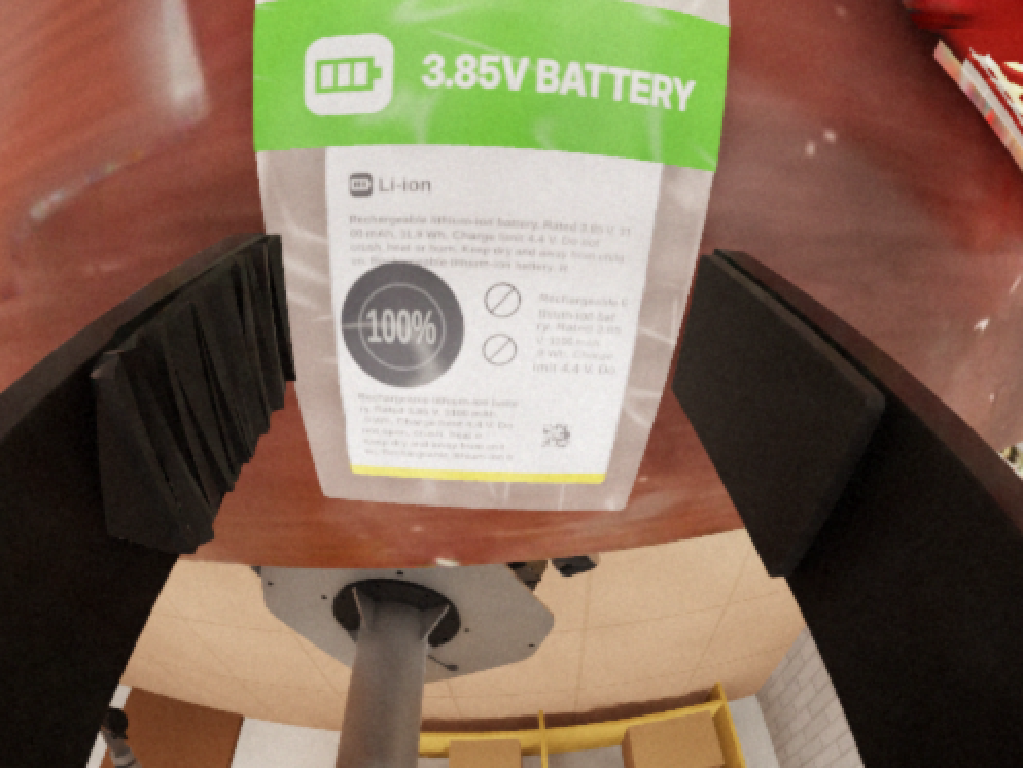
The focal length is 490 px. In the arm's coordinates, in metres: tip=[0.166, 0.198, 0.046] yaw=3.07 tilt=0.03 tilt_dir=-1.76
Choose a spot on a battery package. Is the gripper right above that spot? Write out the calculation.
Battery package: pixel (398, 79)
Going straight down, the gripper lands at: (487, 282)
Offset right in the image ~ -0.018 m
Offset up in the image ~ 0.040 m
Image right, in the arm's axes = (cos(yaw), sin(yaw)) = (cos(3.07), sin(3.07)) = (-0.997, 0.072)
Image up, in the arm's axes = (-sin(yaw), cos(yaw)) = (-0.072, -0.997)
Move = offset right * image right + offset up * image up = -0.018 * (-0.997, 0.072) + 0.040 * (-0.072, -0.997) = (0.015, -0.041) m
New position = tip + move = (0.166, 0.198) + (0.015, -0.041) = (0.181, 0.157) m
Distance to move = sqrt(0.015**2 + (-0.041)**2) = 0.044 m
Lined up (within 0.02 m)? 0.044 >= 0.02, so no
